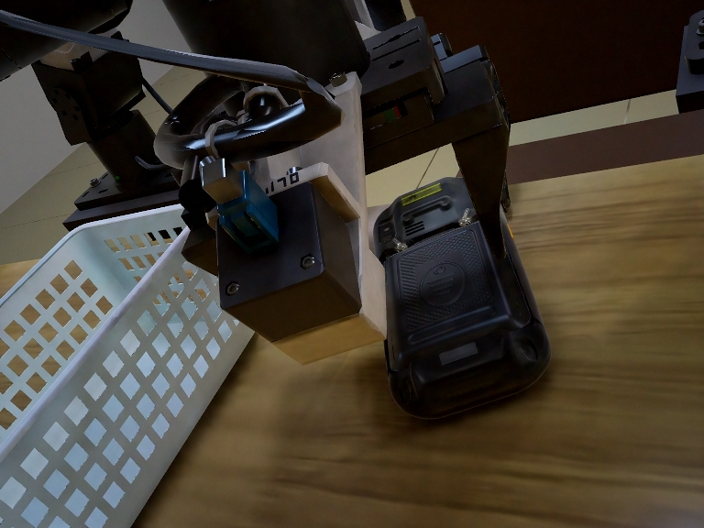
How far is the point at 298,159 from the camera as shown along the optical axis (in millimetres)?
206

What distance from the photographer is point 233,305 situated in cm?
16.4

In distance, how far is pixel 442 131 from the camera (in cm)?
22.3

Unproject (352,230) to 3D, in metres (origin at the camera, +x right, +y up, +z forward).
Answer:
(0.000, 0.010, 0.190)

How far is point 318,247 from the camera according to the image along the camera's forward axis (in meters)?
0.161

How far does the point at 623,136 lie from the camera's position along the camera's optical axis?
0.921 meters

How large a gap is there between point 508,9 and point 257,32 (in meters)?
0.803

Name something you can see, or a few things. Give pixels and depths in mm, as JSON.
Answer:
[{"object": "black handheld scanner", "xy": [434, 385], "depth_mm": 263}, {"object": "white plastic basket", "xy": [108, 470], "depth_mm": 295}]

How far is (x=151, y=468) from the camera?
31.7cm

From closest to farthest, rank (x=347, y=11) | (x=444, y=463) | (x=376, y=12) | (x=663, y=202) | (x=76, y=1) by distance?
(x=76, y=1)
(x=347, y=11)
(x=444, y=463)
(x=663, y=202)
(x=376, y=12)

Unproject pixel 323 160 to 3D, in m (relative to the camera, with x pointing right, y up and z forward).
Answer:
(-0.009, 0.032, 0.204)

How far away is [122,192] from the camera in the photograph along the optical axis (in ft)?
2.260

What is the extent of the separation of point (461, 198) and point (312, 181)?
19.2cm

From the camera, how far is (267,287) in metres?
0.162

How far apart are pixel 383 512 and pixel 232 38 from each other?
18.0 centimetres

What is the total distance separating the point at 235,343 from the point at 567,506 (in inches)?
8.10

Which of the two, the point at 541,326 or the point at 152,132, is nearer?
the point at 541,326
